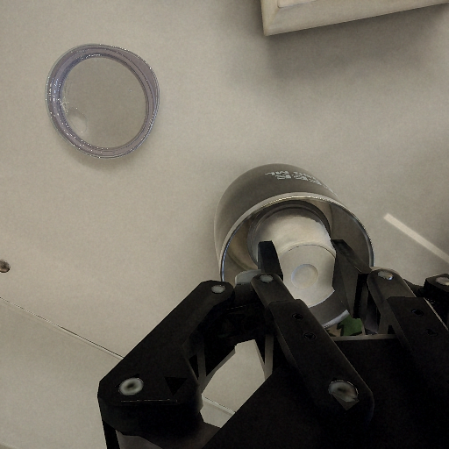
To center the gripper on the clear tumbler lid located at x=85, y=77, go left or right? Answer in a sentence.
=> That's left.
If the end effector travels 6.8 in straight along where it's pointed, does it stop short of the clear tumbler lid?
=> no
